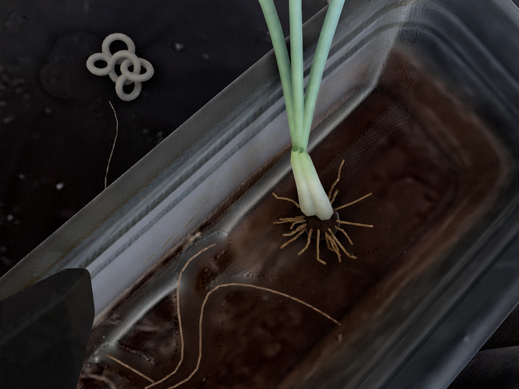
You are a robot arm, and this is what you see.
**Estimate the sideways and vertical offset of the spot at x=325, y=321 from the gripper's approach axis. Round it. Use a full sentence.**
The in-plane displacement from the gripper axis to the spot at x=325, y=321 amounts to 2 cm to the right and 12 cm down.

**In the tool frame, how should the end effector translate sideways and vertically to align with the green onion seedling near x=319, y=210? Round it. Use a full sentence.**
Aligning the claw with the green onion seedling near x=319, y=210 in the tool frame takes 2 cm to the right and 5 cm down.

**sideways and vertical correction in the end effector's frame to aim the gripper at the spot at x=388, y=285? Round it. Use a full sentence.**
In gripper coordinates, pointing the fingers straight at the spot at x=388, y=285 calls for a shift of 5 cm to the right and 10 cm down.

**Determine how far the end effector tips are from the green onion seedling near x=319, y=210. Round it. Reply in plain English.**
Straight-line range from the fingertips to the green onion seedling near x=319, y=210: 18 cm.

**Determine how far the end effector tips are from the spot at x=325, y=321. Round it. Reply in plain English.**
Straight-line range from the fingertips to the spot at x=325, y=321: 21 cm.

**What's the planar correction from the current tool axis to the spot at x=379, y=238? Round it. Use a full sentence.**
The in-plane displacement from the gripper axis to the spot at x=379, y=238 amounts to 5 cm to the right and 8 cm down.

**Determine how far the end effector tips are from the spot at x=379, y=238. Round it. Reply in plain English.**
Straight-line range from the fingertips to the spot at x=379, y=238: 23 cm.

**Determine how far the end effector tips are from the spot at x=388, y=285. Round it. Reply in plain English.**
Straight-line range from the fingertips to the spot at x=388, y=285: 21 cm.

